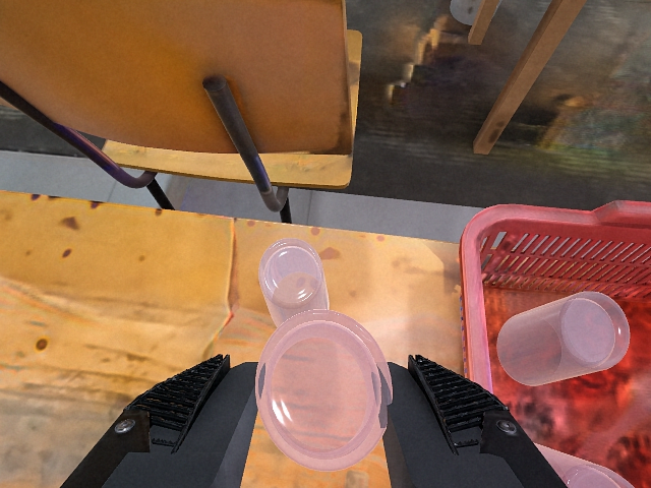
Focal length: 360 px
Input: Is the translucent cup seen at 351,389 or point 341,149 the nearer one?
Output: the translucent cup seen at 351,389
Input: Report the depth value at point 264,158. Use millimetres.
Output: 611mm
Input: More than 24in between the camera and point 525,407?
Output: no
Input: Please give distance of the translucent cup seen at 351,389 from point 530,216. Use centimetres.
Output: 20.5cm
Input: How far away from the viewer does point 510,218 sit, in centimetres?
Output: 26.3cm
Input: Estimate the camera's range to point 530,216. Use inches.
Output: 10.3in
